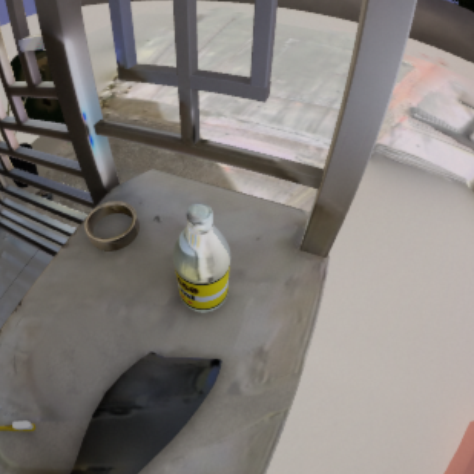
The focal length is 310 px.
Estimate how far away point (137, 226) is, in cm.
50.7
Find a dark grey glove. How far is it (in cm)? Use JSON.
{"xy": [163, 391], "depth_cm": 31.7}
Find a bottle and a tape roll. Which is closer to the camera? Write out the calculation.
Bottle: pixel (209, 249), depth ≈ 32.7 cm
Tape roll: pixel (120, 207), depth ≈ 53.6 cm
Comparison: 32.7 < 53.6
Closer to the camera: bottle
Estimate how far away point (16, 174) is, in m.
0.80
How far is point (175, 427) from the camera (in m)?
0.29
